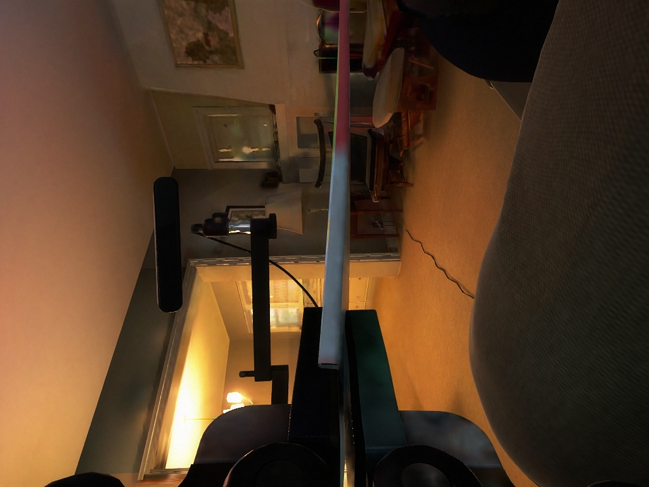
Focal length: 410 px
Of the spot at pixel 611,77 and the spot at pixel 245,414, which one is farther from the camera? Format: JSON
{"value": "spot at pixel 611,77"}
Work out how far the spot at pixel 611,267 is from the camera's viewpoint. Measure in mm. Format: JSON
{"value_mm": 202}
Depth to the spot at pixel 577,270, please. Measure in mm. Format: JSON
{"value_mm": 223}
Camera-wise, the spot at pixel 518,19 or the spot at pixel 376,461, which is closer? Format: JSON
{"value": "spot at pixel 376,461"}
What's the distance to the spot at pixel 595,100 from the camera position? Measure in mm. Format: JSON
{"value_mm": 211}
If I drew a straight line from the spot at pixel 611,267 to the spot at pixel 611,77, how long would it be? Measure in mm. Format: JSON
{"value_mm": 91}
